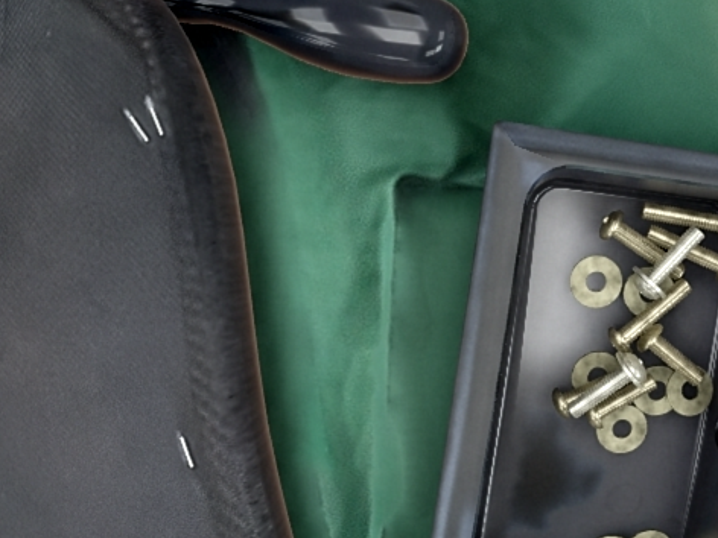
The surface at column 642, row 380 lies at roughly 22 centimeters from the camera.
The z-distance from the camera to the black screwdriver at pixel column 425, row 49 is 22 centimeters.
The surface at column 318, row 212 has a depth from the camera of 26 centimeters.
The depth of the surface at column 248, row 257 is 27 centimeters.
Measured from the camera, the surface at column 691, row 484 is 24 centimeters away.
